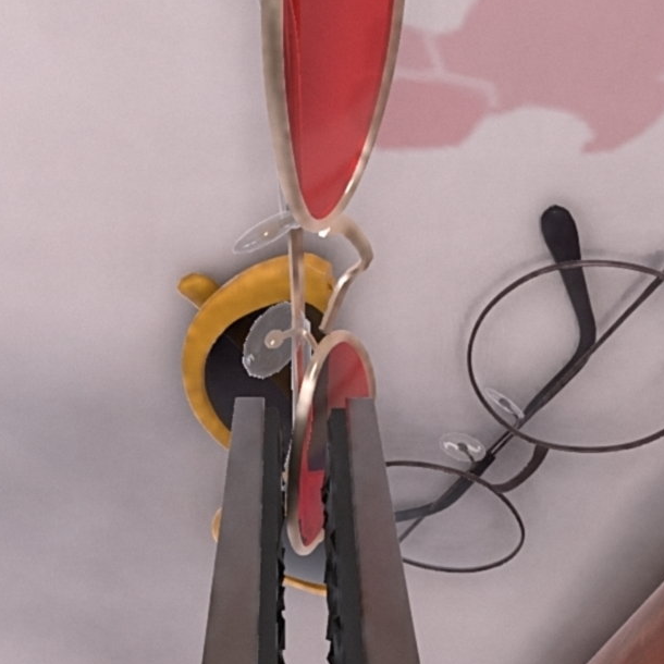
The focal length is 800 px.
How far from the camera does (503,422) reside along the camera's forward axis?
19.8cm

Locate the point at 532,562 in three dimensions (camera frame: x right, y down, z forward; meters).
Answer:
(0.064, 0.073, 0.260)

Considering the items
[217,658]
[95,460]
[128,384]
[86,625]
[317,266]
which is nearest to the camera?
[217,658]

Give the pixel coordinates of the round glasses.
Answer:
[637,357]

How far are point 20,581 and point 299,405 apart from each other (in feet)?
0.787

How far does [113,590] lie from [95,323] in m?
0.140

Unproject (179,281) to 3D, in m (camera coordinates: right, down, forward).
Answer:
(-0.037, -0.012, 0.192)

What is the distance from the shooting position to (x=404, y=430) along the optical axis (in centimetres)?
22.2

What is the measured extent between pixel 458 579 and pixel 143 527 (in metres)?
0.107

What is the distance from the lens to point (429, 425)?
0.220 m

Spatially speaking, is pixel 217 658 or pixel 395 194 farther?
pixel 395 194

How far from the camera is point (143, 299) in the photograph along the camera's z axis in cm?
19.7

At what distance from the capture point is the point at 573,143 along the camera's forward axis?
6.27 inches

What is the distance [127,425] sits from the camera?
0.758ft

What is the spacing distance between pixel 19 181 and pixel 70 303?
0.119ft

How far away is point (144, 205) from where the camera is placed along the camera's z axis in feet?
0.581

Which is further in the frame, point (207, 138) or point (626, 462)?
point (626, 462)

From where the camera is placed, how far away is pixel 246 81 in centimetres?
15.5
